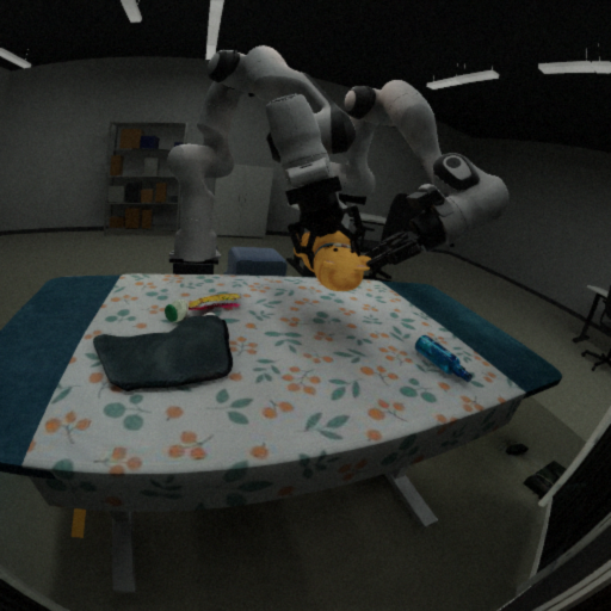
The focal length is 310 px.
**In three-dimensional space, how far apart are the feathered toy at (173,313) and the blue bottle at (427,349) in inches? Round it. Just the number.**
21

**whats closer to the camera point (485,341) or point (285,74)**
point (285,74)

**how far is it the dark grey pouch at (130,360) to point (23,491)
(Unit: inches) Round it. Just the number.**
39

